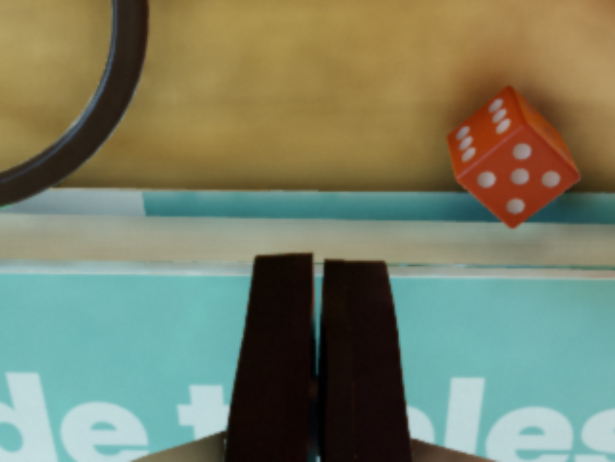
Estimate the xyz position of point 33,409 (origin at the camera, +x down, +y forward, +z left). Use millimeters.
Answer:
(31, 154, 48)

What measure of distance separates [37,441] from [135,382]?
0.024 metres

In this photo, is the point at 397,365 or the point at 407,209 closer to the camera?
the point at 397,365

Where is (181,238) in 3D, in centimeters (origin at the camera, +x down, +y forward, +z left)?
(0.1, 15.0, 2.2)

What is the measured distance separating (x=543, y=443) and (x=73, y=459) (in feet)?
0.280

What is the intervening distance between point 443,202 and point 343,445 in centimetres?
8.5

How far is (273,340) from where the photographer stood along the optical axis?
83 mm

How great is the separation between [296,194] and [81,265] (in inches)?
1.54

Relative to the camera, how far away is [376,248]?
14.7 centimetres

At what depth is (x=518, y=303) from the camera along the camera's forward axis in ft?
0.451

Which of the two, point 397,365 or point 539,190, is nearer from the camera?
point 397,365

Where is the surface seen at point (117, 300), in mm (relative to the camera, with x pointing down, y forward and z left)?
(11, 139, 31)

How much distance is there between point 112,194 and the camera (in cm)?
15.4

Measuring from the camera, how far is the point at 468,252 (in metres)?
0.146

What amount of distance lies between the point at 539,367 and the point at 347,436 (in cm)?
8.0

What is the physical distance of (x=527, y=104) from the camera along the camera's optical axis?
0.463 ft

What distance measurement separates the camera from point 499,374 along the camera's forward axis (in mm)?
147

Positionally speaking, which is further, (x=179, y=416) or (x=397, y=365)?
(x=179, y=416)

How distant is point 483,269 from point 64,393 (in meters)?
0.075

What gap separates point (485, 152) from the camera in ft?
0.437

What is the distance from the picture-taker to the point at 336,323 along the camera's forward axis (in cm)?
8.7
